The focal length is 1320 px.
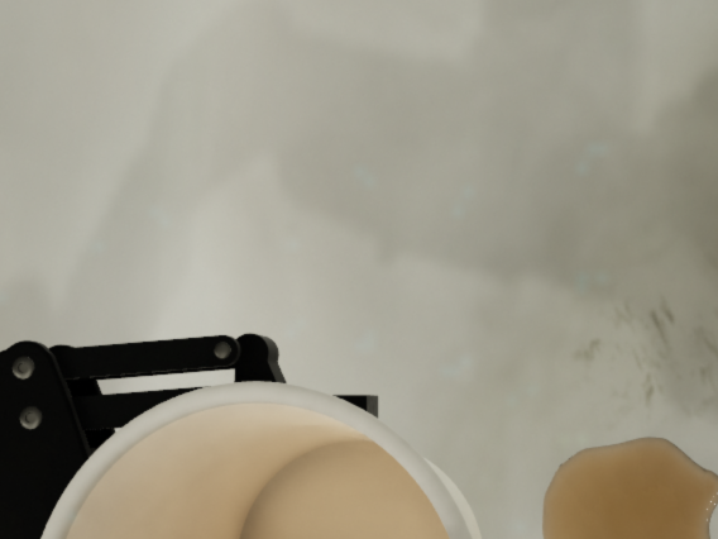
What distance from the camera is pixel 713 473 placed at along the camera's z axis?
407 millimetres

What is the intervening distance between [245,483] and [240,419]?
0.05 metres

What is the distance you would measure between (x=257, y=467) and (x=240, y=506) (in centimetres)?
1.3

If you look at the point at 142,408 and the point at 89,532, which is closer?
the point at 89,532

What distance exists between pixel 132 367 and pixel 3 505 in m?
0.04

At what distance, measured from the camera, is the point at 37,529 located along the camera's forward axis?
0.878 ft

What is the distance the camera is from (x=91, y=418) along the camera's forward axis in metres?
0.27

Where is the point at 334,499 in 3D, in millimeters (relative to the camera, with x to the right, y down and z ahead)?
(-5, 47, 276)

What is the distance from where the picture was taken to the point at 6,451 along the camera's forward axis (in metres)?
0.27

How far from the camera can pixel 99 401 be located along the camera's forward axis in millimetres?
271

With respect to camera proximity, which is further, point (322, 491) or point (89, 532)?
point (322, 491)

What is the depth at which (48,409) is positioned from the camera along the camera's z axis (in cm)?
27.0

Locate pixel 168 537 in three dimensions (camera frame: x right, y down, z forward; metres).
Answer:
(-0.035, 0.049, 0.246)

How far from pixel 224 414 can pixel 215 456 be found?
0.03 meters

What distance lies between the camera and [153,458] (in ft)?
0.72

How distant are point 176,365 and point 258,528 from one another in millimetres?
39

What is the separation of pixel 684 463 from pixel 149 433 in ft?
0.81

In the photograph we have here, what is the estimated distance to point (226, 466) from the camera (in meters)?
0.25

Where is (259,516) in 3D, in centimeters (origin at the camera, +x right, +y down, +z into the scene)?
(-2.1, 5.1, 27.9)

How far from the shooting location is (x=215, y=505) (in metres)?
0.26
